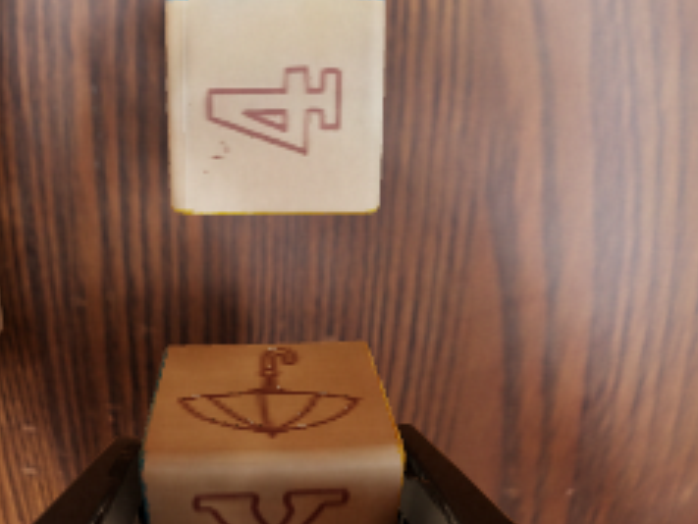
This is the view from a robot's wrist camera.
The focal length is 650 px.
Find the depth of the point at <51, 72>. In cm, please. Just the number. 10.4
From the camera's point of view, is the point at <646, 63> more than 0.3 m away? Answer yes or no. no
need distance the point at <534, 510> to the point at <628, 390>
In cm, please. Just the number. 4.0
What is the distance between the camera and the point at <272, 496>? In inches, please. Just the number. 2.8
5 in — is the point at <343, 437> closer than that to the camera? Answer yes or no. yes
